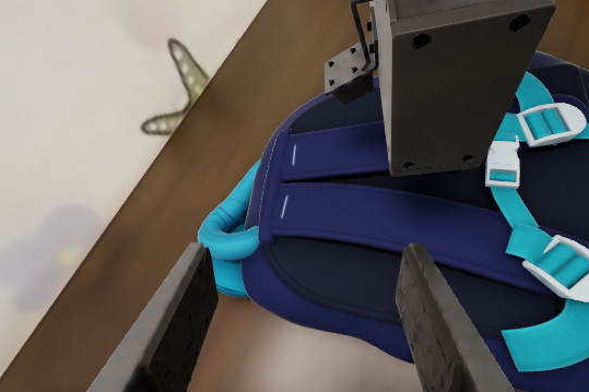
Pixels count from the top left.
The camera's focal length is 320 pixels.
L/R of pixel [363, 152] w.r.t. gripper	right
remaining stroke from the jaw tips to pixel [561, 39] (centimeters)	30.4
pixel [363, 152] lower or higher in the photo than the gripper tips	higher
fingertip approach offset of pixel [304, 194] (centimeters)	15.3
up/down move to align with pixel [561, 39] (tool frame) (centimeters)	6.7 up
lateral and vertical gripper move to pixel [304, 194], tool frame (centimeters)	0.5 left, then 4.3 down
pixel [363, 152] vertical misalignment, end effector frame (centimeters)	1.3 down
